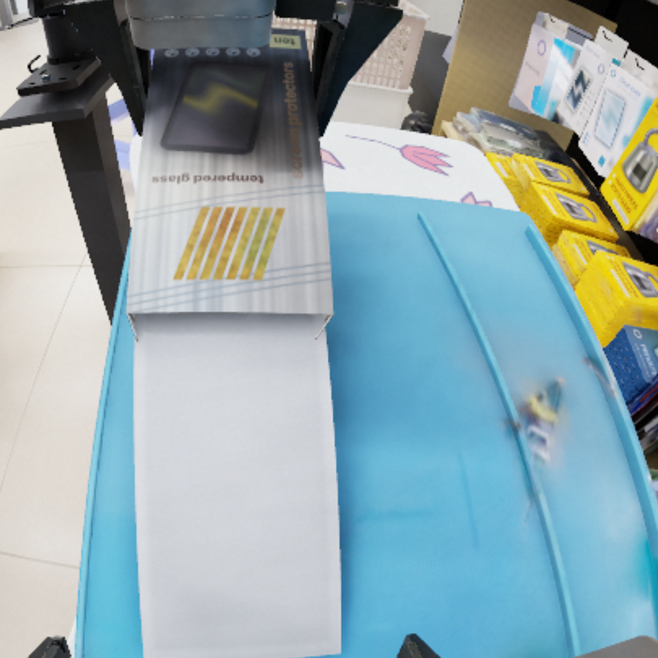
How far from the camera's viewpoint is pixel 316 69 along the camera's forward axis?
219mm

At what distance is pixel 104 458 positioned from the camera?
0.609 ft

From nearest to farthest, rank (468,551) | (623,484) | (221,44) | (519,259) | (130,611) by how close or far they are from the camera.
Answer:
1. (221,44)
2. (130,611)
3. (468,551)
4. (623,484)
5. (519,259)

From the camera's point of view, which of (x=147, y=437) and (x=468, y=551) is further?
(x=468, y=551)

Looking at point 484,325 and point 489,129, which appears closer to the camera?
point 484,325

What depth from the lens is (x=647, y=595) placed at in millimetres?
188

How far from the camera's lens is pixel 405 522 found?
193mm

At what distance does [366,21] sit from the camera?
0.555 feet

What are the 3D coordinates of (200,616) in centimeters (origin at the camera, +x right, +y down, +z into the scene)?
(-4.4, 10.5, 14.4)

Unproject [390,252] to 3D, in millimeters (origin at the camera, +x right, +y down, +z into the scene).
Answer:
(41, -50, 307)

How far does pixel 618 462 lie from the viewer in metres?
0.237

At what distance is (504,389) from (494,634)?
0.126 metres

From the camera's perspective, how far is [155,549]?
0.491ft

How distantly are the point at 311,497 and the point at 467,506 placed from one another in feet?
0.269

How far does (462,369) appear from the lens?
25.5 centimetres

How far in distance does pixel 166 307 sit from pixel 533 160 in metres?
1.044

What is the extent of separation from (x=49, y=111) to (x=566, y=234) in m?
0.803
